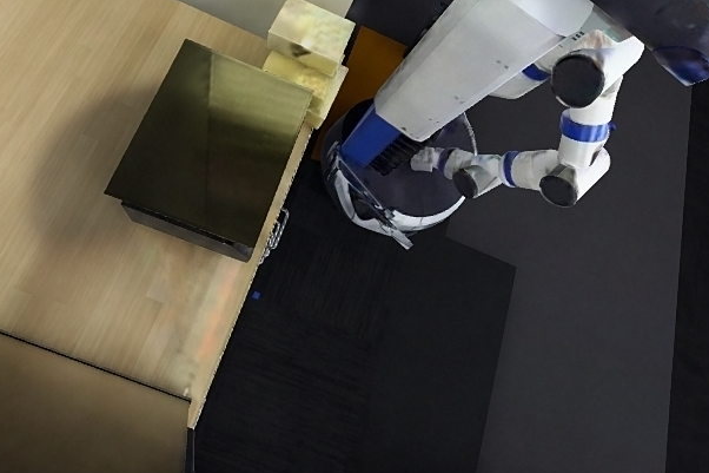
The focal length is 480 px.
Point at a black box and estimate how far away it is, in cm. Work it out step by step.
Position in the image: (209, 148)
Endpoints: (143, 115), (284, 169)
Size in the image = √((284 - 143)² + (169 - 115)²) = 151 px
Physical size ≈ 27.2 cm
Depth = focal length × physical size / size in the image = 480 × 27.2 / 151 = 86.5 cm
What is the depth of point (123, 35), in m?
1.103
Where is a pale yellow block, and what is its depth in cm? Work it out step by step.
Position in the image: (302, 20)
Endpoints: (275, 19), (343, 50)
Size in the image = √((343 - 275)² + (50 - 19)²) = 75 px
Physical size ≈ 15.7 cm
Depth = focal length × physical size / size in the image = 480 × 15.7 / 75 = 100.5 cm
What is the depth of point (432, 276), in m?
2.001
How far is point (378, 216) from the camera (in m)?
1.675
